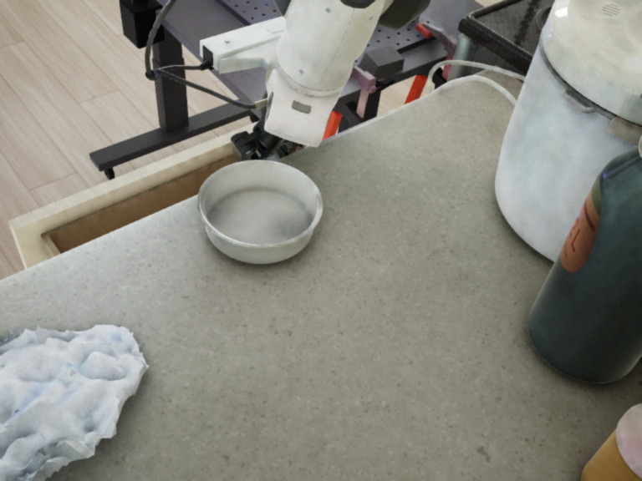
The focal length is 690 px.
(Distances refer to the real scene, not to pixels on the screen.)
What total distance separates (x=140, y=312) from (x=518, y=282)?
40.5 cm

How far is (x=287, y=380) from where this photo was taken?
0.66 meters

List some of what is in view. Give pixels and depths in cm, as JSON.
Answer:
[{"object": "round dish", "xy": [287, 203], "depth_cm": 81.6}]

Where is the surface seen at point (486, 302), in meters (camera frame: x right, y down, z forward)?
(0.177, 0.067, 0.742)

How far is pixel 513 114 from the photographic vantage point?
0.79 m

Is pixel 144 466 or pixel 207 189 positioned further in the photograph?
pixel 207 189

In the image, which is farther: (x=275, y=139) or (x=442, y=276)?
(x=275, y=139)

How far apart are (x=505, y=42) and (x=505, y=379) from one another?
1.869ft

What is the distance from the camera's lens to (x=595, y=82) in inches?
24.85

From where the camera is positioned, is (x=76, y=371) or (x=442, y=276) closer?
(x=76, y=371)

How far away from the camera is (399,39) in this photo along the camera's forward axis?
1263 mm

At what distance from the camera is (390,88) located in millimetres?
2575

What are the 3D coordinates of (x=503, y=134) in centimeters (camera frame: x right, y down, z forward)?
(24.9, -14.5, 94.5)

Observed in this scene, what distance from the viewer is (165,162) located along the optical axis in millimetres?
903

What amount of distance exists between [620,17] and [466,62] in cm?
35.2

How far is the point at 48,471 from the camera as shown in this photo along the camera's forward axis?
1.768 feet

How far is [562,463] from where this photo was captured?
62.3cm
